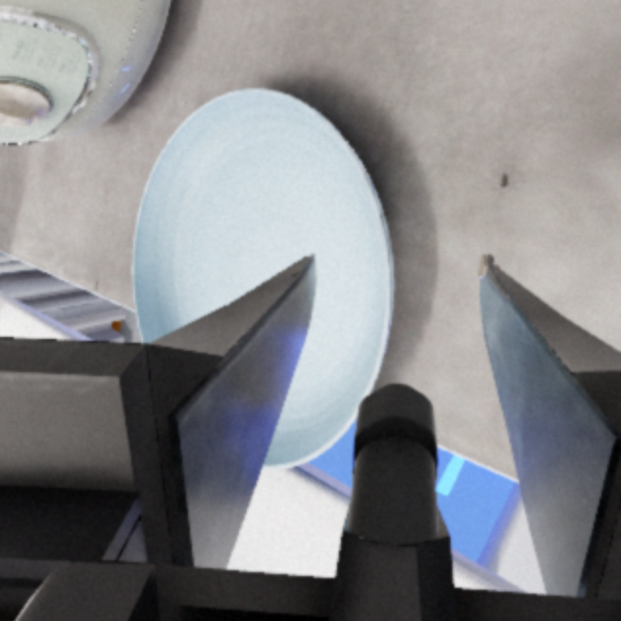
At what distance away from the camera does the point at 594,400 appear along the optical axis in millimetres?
69

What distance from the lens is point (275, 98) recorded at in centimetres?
22.1

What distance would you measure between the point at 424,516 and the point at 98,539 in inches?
1.54

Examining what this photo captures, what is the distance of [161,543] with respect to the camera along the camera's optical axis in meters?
0.083

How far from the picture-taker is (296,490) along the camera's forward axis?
29.4cm

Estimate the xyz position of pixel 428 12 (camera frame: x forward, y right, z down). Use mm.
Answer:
(173, 58, -147)

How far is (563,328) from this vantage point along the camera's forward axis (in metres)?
0.088

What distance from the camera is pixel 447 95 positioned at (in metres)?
0.179

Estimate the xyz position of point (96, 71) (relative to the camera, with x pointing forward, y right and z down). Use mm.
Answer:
(282, -136, -162)

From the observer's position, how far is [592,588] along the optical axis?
0.079 metres

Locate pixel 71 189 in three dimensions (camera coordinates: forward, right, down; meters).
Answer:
(0.425, -0.203, -0.124)

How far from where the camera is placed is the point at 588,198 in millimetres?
154

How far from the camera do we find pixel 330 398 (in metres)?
0.259
